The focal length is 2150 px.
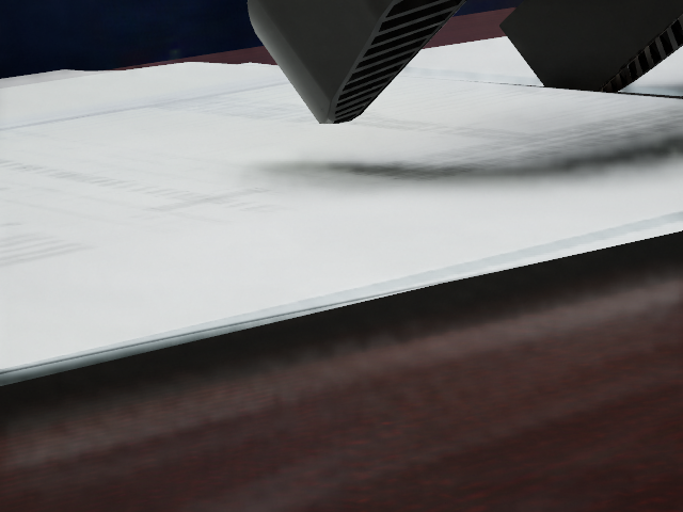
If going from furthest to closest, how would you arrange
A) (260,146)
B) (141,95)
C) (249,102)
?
(141,95)
(249,102)
(260,146)

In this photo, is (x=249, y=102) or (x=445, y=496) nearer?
(x=445, y=496)

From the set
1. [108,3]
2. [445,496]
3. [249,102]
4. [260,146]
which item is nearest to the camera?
[445,496]

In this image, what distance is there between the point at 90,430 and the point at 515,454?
5.3 centimetres

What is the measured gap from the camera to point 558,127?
0.413 m

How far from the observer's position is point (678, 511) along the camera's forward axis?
20.4 centimetres

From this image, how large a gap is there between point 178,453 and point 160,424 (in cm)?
1.3

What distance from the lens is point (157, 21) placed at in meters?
0.670

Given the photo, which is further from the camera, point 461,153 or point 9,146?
point 9,146

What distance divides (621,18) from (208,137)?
0.314 feet

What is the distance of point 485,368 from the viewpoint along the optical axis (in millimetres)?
263

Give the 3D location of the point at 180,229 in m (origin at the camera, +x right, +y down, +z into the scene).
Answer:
(-0.025, -0.004, 0.337)

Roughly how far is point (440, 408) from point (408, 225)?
7.7 cm

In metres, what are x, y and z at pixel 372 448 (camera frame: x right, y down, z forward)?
(0.003, 0.021, 0.233)

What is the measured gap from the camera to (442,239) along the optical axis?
307 millimetres

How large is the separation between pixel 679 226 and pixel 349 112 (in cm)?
9.5

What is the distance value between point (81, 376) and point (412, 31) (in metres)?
0.118

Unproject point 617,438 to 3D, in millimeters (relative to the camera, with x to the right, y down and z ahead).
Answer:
(29, 20, 229)

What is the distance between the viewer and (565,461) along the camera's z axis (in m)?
0.223

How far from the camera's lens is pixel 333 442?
0.778 feet

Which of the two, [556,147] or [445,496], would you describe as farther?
[556,147]

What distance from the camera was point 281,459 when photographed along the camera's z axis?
0.762 feet

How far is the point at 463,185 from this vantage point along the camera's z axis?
0.355m
